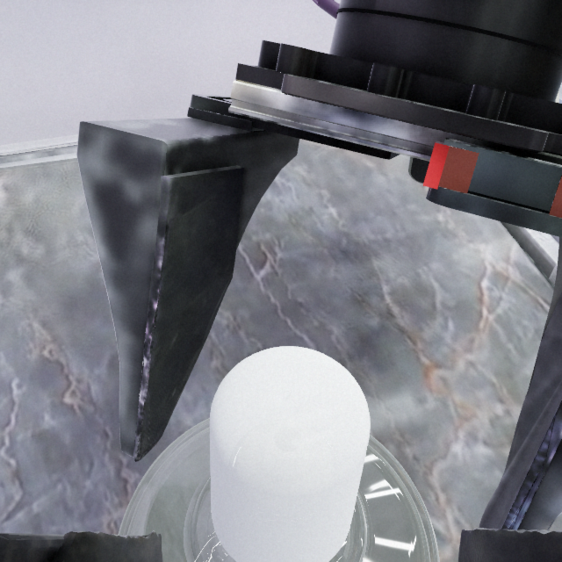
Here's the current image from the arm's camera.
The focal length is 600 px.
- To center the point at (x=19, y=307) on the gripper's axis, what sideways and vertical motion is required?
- 11.2 cm to the left, 2.0 cm down
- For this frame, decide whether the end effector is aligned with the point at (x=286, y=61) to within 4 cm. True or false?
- false
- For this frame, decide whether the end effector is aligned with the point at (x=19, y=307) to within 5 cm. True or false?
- false
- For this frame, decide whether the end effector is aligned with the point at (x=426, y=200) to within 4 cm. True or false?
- false
